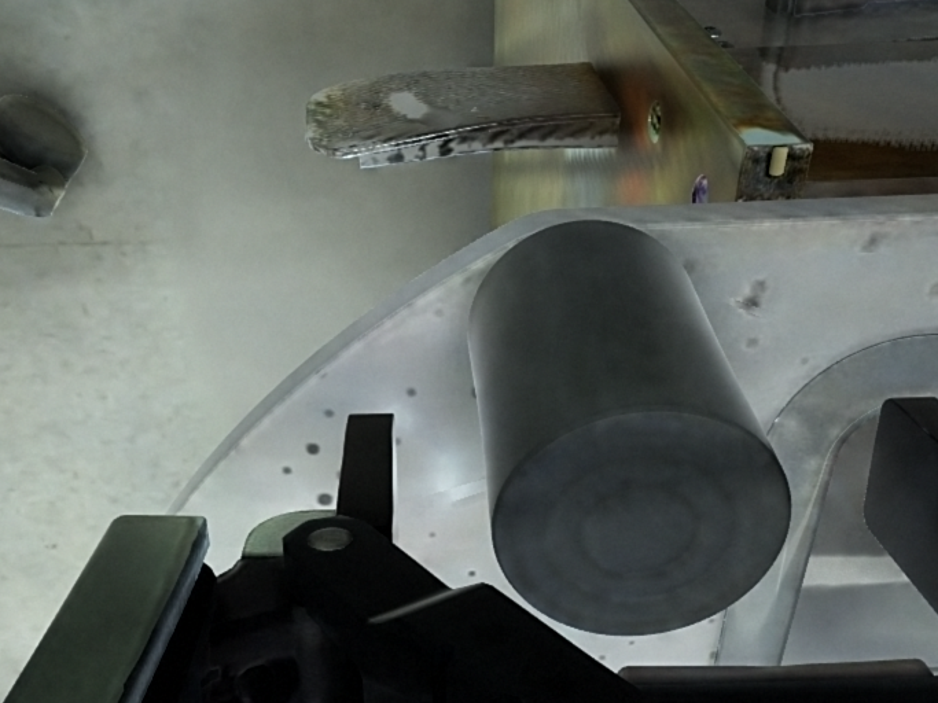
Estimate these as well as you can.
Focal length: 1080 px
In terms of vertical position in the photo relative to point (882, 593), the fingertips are further up.
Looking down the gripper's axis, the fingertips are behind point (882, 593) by 4.9 inches.
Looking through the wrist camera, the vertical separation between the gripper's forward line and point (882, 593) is 4.4 inches down.
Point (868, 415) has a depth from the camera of 8.4 inches.
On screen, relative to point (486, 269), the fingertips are lower.
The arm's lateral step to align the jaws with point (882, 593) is 4.5 inches right.
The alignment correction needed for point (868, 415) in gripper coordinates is 2.2 inches right and 0.6 inches down.
